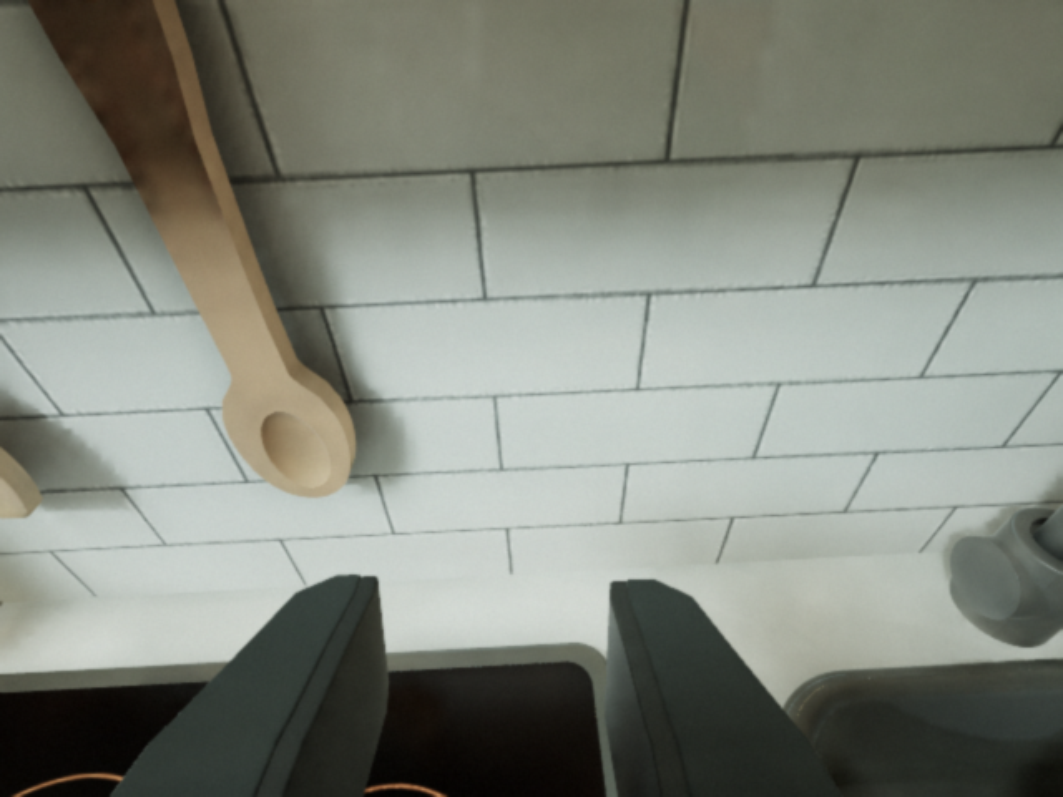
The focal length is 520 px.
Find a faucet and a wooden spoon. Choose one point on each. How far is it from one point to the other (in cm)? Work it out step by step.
Faucet: pixel (1007, 603), depth ≈ 20.2 cm
Wooden spoon: pixel (259, 410), depth ≈ 15.4 cm
Difference across the image ≈ 27.5 cm
Depth difference = 20.2 − 15.4 = 4.8 cm
Distance = √(difference across the image² + depth difference²) = √(27.5² + 4.8²) = 27.9 cm
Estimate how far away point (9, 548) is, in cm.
22.4
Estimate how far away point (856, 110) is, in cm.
12.6
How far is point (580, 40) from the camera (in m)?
0.12
